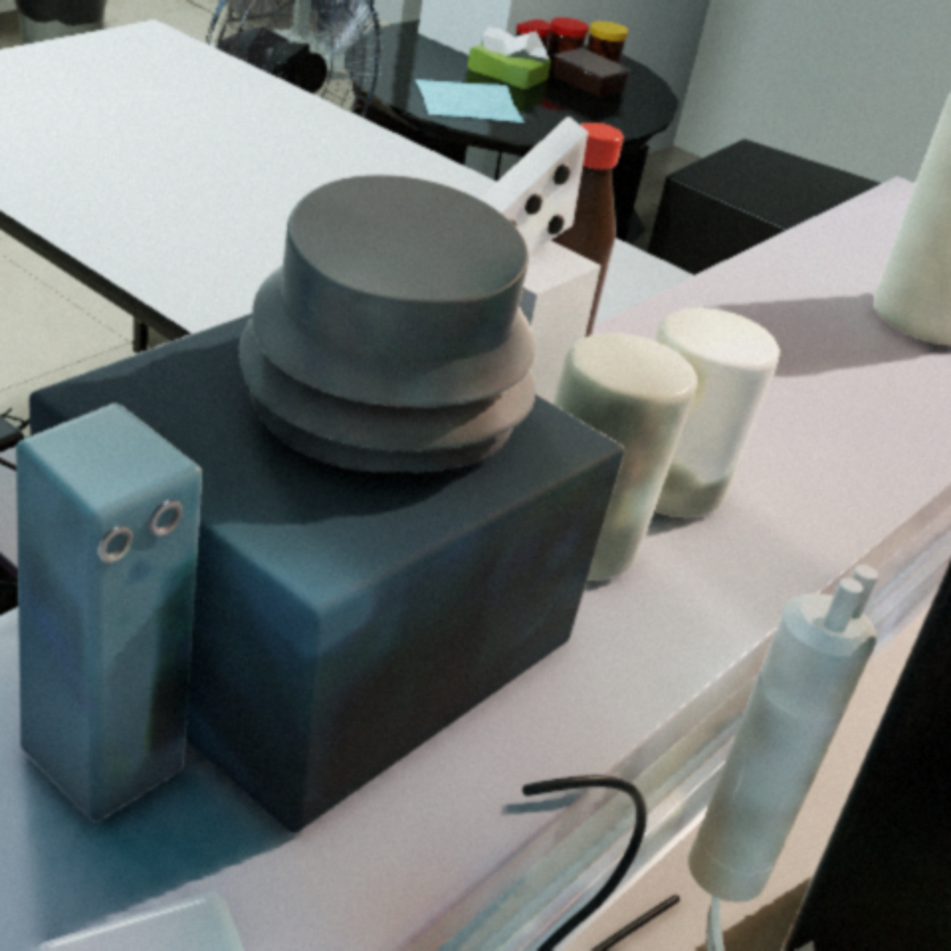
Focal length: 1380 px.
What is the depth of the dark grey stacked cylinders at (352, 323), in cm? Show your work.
Actual span: about 16.1 cm
Opposite edges: (248, 323), (528, 323)
Span in pixels = 528 - 248 = 280 px
Distance from the camera = focal length * actual span / span in pixels = 1380 * 16.1 / 280 = 79.4 cm
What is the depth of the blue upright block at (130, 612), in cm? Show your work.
Actual span: about 9.4 cm
Opposite edges: (18, 612), (193, 612)
Span in pixels = 193 - 18 = 175 px
Distance from the camera = focal length * actual span / span in pixels = 1380 * 9.4 / 175 = 74.1 cm
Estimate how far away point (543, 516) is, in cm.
80.2
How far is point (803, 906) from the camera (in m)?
0.929
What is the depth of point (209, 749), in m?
0.801
